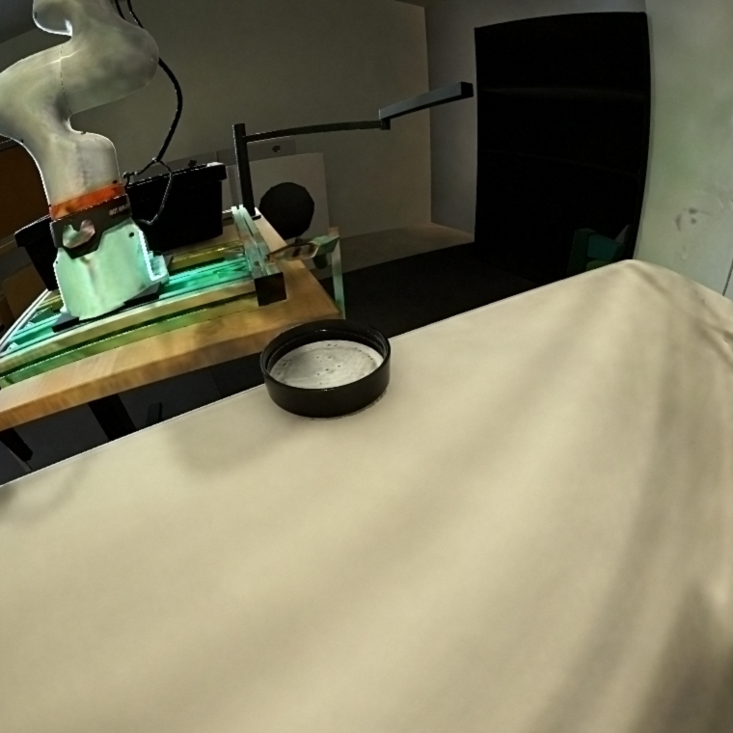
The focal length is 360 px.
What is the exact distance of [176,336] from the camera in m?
0.410

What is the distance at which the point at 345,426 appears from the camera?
12.0 centimetres

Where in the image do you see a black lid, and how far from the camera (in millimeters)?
[358,373], 138 millimeters

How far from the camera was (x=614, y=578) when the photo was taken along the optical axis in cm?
6.6

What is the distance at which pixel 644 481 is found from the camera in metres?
0.088

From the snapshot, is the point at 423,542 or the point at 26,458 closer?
the point at 423,542

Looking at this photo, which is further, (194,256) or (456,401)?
(194,256)

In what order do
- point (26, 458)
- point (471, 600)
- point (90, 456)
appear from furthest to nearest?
point (26, 458) > point (90, 456) > point (471, 600)

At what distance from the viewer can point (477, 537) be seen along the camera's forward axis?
8.3cm

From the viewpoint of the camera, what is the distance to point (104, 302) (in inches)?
14.83

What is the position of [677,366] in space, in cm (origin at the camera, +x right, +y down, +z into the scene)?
(16.0, 0.0, 13.6)

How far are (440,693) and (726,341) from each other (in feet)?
0.860

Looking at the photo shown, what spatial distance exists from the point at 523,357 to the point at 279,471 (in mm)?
112

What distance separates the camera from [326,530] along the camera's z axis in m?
0.088

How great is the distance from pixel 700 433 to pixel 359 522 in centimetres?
13.9

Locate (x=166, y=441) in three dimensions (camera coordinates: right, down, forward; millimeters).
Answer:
(-73, 27, 115)

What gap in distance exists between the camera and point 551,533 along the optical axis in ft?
0.265
